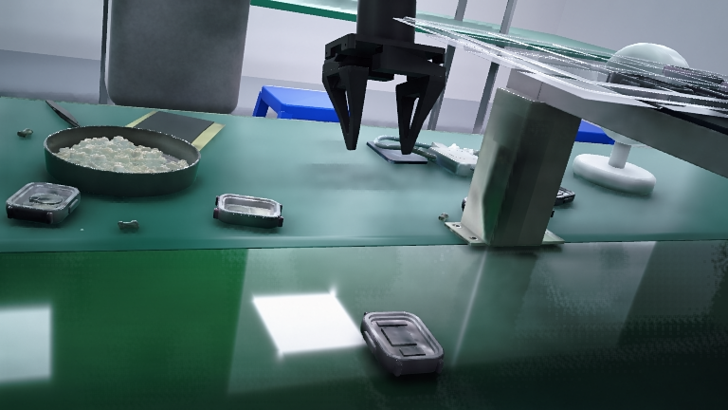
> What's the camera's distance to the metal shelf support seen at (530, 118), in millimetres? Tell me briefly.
466 millimeters or so.
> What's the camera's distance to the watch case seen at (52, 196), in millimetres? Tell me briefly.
425 millimeters or so.
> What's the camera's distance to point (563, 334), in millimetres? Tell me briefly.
402 millimeters or so.
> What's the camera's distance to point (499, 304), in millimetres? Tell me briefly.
424 millimeters or so.
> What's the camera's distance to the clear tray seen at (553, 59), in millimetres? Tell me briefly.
398 millimeters or so.
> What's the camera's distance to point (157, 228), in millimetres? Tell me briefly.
426 millimeters or so.
